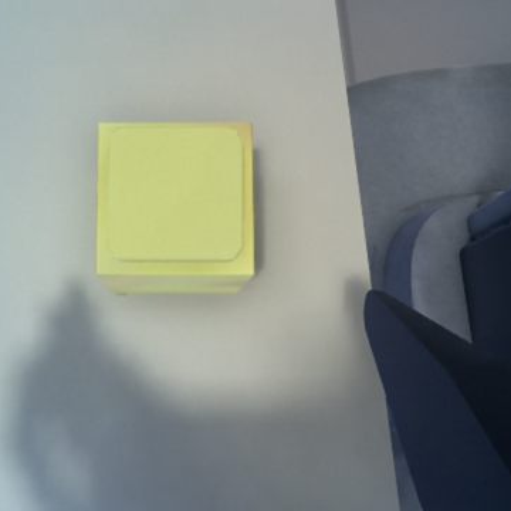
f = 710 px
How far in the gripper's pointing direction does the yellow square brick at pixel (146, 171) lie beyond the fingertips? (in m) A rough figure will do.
0.03
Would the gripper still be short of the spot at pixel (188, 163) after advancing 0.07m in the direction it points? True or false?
false
